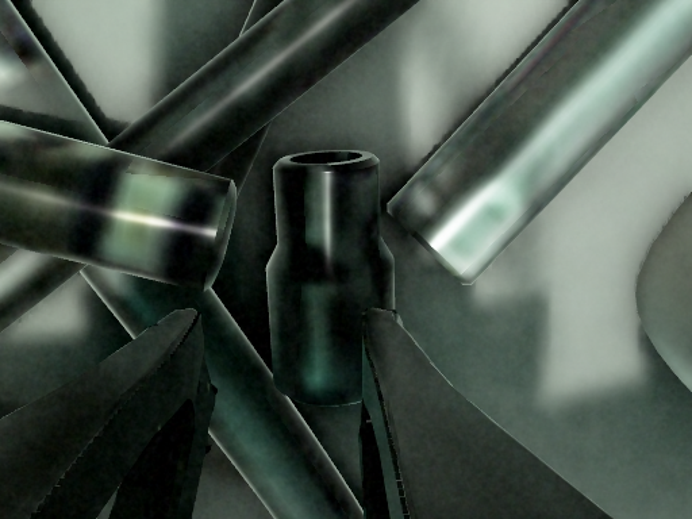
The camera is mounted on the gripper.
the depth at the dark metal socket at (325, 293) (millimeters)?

About 116 mm

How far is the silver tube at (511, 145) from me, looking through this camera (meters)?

About 0.118 m

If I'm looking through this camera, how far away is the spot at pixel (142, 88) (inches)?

About 4.7 in

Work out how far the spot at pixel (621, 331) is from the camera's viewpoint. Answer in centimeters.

About 16.0 cm

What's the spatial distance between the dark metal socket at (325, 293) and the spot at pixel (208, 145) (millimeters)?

About 32 mm

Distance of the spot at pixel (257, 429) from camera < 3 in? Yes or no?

No

